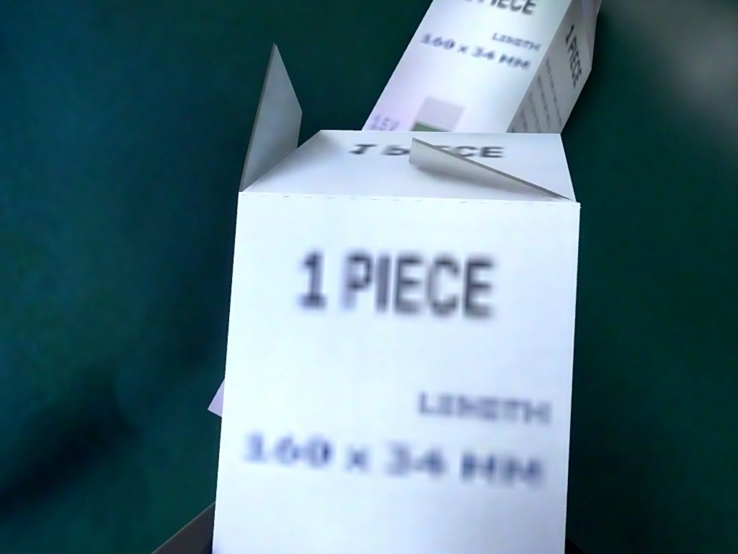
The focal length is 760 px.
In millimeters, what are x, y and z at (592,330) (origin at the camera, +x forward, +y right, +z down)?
(233, 69, 17)

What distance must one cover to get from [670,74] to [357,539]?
22.2 cm

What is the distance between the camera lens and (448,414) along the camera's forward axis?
0.088 meters

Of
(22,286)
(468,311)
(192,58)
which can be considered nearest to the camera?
(468,311)

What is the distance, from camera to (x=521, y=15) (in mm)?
231

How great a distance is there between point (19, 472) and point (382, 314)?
0.222m

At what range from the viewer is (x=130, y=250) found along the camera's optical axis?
28.6 cm

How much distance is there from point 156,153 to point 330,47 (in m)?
0.080

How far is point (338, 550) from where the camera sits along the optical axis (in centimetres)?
8.9

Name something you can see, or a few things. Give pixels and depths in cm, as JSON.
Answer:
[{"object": "white carton", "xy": [428, 309], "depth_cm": 8.9}]

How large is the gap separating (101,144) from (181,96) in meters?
0.038

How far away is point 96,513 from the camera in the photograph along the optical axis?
25.1cm

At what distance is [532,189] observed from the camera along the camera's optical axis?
9.0cm

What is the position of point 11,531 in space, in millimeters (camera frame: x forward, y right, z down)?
(256, -121, 86)

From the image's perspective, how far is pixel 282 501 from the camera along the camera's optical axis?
91 millimetres

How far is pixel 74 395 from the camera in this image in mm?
269

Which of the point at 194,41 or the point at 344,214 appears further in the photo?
the point at 194,41

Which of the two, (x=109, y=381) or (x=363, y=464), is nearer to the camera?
(x=363, y=464)
